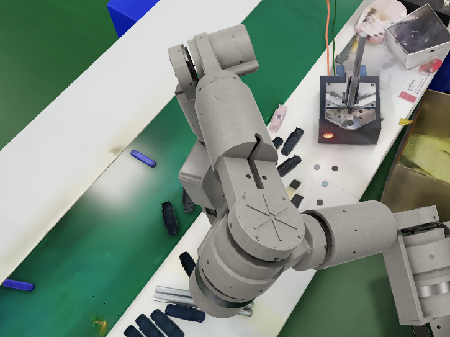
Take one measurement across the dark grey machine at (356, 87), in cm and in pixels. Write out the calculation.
True span: about 14.9 cm
Edge pixels: (319, 87), (379, 88)
Span in the image = sqrt((379 - 319)^2 + (88 - 87)^2) = 60 px
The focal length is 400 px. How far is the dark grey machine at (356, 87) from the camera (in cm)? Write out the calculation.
Distance from the camera = focal length * true span / span in the image = 400 * 14.9 / 60 = 99.3 cm
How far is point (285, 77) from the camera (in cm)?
115.4
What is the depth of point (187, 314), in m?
0.86
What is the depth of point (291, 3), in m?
1.29
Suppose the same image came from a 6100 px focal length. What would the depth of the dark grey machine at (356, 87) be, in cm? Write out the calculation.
Distance from the camera = focal length * true span / span in the image = 6100 * 14.9 / 60 = 1514.8 cm
